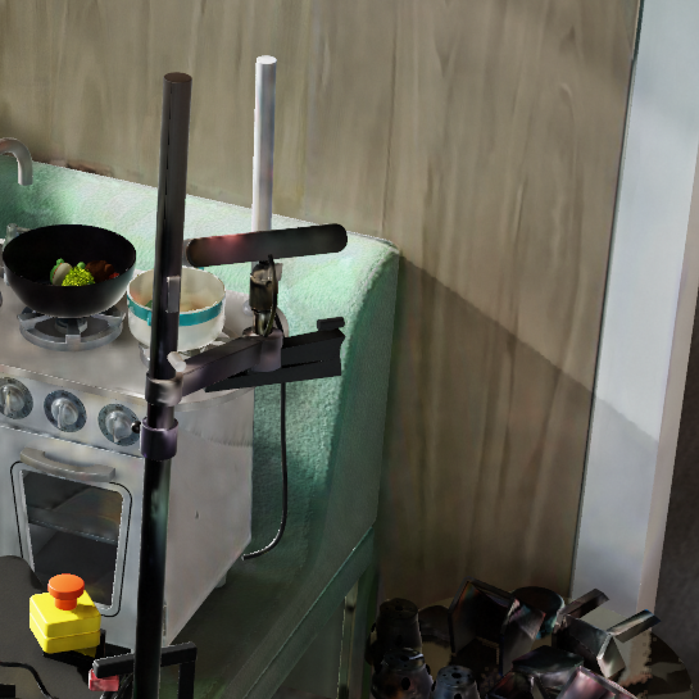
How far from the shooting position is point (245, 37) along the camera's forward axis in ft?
13.848

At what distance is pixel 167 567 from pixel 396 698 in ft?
1.263

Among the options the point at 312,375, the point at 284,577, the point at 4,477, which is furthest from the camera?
the point at 284,577

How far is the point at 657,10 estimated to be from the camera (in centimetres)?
398.5

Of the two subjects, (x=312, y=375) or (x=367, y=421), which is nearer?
(x=312, y=375)

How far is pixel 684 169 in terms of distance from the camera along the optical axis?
13.338 feet

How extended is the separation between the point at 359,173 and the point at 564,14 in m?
0.401

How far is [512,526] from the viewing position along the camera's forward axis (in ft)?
14.420

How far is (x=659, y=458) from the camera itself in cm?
428.5

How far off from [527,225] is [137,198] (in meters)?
0.573

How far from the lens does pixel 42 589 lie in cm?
350.5

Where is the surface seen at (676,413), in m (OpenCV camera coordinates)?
(0.473, 0.093, 4.333)

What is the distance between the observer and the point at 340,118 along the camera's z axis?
13.846ft

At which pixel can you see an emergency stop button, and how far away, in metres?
[66,603], 3.335 metres

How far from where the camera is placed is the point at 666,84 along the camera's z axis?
402.3 centimetres

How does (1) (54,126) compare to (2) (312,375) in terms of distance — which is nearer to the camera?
(2) (312,375)

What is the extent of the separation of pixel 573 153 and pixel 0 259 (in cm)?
80.0

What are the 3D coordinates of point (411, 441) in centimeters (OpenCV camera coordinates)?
(9.0, 13.5, 439.7)
